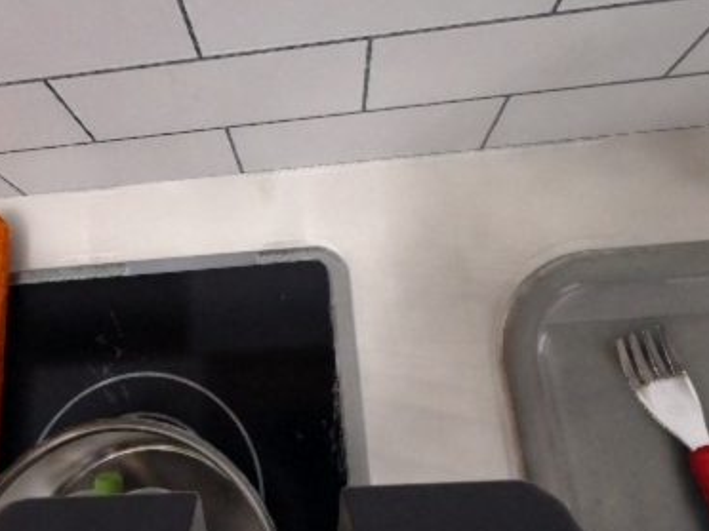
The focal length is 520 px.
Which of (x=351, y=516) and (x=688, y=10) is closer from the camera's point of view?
(x=351, y=516)

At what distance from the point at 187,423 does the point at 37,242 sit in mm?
105

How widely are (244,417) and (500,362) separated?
0.094m

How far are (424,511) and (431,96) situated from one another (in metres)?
0.160

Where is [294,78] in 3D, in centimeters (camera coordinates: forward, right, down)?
(16.4, -2.1, -5.9)

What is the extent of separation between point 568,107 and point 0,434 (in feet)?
0.803

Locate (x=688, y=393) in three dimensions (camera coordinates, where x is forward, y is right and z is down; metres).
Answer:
(0.263, 0.144, 0.057)

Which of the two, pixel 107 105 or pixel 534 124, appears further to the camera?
pixel 534 124

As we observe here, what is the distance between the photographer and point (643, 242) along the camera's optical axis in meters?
0.217

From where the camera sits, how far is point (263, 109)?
17.7 cm

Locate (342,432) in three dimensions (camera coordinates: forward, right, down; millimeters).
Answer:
(186, -7, 60)

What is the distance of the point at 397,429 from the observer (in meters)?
0.192

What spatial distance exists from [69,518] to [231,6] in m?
0.128

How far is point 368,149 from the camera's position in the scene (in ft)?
0.702

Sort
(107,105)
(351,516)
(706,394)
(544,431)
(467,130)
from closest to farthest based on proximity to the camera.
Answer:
1. (351,516)
2. (107,105)
3. (544,431)
4. (467,130)
5. (706,394)

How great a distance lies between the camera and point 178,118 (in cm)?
17.4

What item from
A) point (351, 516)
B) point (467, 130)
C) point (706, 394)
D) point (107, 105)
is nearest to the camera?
point (351, 516)

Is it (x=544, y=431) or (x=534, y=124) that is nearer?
(x=544, y=431)

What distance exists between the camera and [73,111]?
16.1 cm

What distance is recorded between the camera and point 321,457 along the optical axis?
0.600 ft

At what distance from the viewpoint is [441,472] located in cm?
18.8

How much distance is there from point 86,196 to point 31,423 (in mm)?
97

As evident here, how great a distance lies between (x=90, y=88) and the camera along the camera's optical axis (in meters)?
0.152
